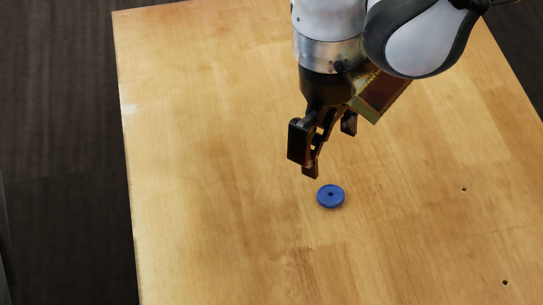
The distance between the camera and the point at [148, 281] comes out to 1.157 m.
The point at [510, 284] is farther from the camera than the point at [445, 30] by 0.252 m.
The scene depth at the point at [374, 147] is 1.308 m.
